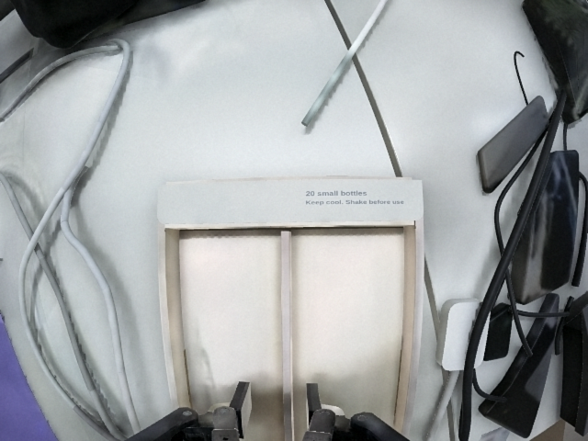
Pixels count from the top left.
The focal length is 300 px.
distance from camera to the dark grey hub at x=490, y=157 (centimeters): 20.7
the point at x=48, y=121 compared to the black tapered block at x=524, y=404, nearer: black tapered block at x=524, y=404
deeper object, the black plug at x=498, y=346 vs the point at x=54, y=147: point at x=54, y=147
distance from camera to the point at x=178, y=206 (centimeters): 19.5
